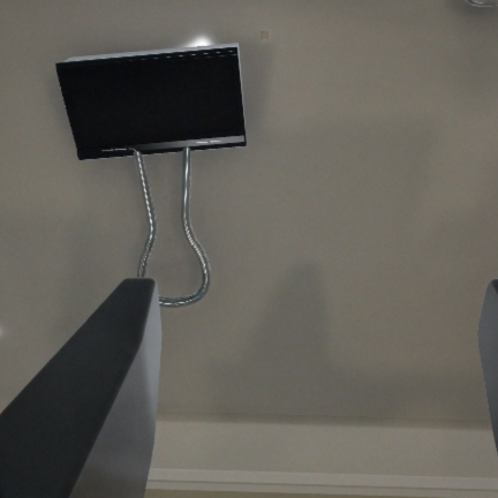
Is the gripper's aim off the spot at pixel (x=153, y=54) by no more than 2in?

yep

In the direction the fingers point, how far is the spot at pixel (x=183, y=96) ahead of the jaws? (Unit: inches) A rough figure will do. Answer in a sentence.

Projected onto the approach axis, the distance from the fingertips to the spot at pixel (x=183, y=96) comes to 2in.

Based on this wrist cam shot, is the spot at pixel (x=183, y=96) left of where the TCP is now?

yep

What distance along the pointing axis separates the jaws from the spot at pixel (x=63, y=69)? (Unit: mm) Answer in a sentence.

Looking down the gripper's axis, the fingertips are behind the spot at pixel (x=63, y=69) by 53mm.

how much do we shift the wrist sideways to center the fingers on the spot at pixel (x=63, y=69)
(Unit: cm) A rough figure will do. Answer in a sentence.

The lateral shift required before the jaws line up with the spot at pixel (x=63, y=69) is 4cm left.

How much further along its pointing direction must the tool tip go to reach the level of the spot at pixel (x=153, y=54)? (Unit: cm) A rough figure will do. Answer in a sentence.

For the fingertips to be even with the spot at pixel (x=153, y=54), the arm must advance 5cm.

